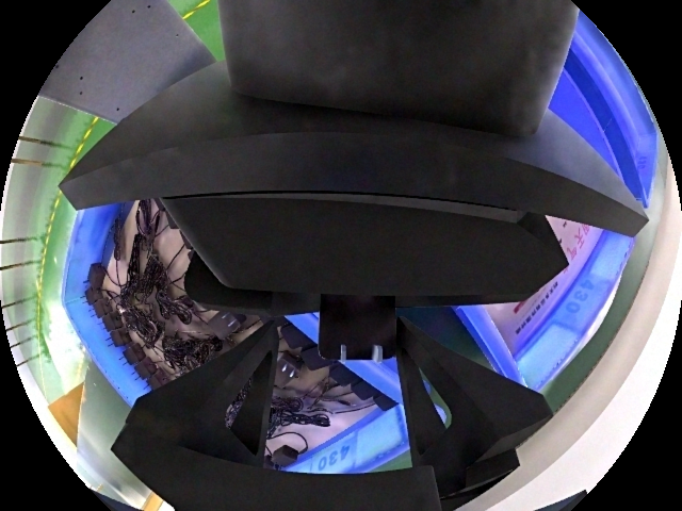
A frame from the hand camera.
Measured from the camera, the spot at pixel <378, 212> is 1.0 in away.
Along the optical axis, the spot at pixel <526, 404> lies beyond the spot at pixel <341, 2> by 0.9 in.
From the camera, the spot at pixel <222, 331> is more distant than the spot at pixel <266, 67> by 10.6 in.
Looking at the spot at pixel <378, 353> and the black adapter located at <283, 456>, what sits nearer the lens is the spot at pixel <378, 353>.
